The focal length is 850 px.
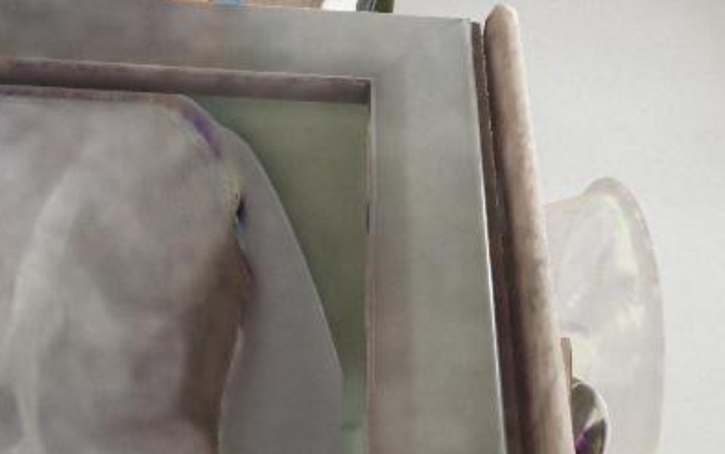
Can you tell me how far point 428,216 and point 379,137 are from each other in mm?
50

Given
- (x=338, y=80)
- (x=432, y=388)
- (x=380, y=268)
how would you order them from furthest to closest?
(x=338, y=80) > (x=380, y=268) > (x=432, y=388)

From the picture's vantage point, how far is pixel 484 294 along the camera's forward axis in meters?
0.342

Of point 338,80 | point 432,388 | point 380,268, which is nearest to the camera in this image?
point 432,388

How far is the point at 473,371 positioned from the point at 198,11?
0.772ft

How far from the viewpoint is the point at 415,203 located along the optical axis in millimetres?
369

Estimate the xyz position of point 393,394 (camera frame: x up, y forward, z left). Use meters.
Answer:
(-0.062, 0.313, -0.012)

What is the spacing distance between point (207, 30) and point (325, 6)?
196mm

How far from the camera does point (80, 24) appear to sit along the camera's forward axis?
42.6cm

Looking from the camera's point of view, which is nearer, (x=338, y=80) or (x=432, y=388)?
(x=432, y=388)

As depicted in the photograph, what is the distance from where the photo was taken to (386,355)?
1.059 ft

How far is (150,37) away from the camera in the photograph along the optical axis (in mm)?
423

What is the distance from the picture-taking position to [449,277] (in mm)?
346

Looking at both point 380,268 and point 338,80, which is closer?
point 380,268

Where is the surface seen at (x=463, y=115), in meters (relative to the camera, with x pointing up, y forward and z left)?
(0.053, 0.403, -0.048)

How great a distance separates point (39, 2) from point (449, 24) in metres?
0.204

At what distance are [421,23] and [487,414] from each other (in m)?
0.218

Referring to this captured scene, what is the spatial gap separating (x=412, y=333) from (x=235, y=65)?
166 millimetres

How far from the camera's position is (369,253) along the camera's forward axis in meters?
0.352

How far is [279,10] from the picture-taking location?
44.1 cm

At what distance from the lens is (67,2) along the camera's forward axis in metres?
0.435

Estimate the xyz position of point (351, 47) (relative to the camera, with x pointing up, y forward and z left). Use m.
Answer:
(0.089, 0.427, 0.005)
